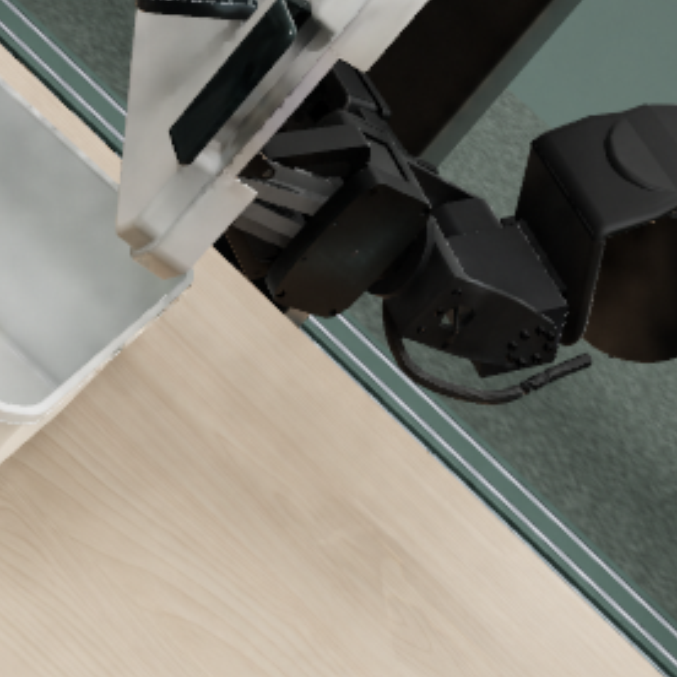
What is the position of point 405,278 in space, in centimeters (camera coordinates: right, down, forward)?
(3.2, -2.8, 87.3)

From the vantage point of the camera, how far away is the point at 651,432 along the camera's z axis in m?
2.416

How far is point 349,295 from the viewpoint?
873 millimetres

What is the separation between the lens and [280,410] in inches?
44.13

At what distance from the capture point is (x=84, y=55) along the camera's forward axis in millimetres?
2278

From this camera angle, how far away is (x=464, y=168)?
257.2 cm

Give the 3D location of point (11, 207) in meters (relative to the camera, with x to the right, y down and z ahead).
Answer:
(-0.176, -0.071, 0.991)

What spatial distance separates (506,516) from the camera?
7.002ft

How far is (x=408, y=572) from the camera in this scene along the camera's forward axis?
3.594 ft

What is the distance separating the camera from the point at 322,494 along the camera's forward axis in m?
1.096

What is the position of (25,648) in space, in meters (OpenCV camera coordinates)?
(-0.154, 0.152, 0.916)

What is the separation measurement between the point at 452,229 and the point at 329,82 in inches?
3.87

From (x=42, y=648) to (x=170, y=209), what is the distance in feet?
1.066

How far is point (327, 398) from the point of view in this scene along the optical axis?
1151mm

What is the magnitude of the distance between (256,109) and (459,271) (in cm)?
21.6
